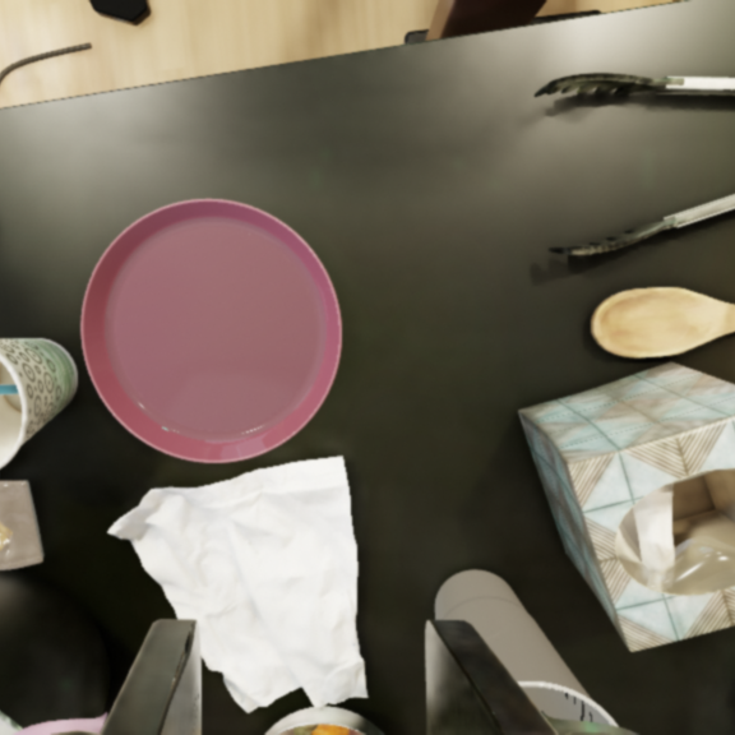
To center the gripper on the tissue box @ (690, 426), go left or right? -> right
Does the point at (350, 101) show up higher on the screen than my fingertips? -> yes
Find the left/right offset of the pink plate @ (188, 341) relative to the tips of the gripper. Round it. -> left: 0.07 m
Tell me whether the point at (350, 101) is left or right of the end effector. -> right
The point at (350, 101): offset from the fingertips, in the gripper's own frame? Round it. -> right: 0.05 m, up: 0.23 m and forward: 0.38 m
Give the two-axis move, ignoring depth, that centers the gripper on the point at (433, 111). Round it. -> right: 0.10 m and up: 0.22 m
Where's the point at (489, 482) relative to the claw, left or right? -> right
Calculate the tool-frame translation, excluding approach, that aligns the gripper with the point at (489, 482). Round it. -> right: 0.15 m and down: 0.04 m
